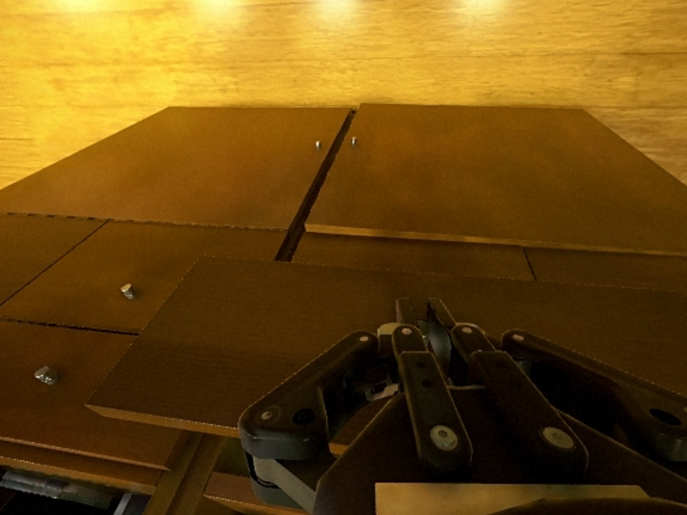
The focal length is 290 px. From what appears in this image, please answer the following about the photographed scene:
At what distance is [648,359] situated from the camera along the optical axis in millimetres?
152

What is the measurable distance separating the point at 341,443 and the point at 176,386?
0.313 feet

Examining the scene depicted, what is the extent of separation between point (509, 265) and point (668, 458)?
1.247ft

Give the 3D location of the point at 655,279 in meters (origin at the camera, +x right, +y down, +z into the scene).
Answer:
(0.421, 0.030, 0.375)

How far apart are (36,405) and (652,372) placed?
1.684 ft

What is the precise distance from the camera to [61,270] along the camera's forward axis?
0.47 m

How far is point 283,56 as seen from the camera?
98.6 centimetres

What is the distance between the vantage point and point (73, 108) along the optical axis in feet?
4.10

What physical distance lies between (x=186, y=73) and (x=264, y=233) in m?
0.93

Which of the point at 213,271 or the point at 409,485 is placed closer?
the point at 409,485

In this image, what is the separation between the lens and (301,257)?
454 millimetres

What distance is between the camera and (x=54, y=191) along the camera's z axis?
2.191 feet

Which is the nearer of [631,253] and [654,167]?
[631,253]

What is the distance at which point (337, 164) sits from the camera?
2.173 feet

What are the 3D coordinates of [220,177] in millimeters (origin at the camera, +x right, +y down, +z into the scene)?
(-273, -177, 675)

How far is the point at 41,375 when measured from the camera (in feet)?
1.03

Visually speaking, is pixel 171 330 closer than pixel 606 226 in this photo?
Yes
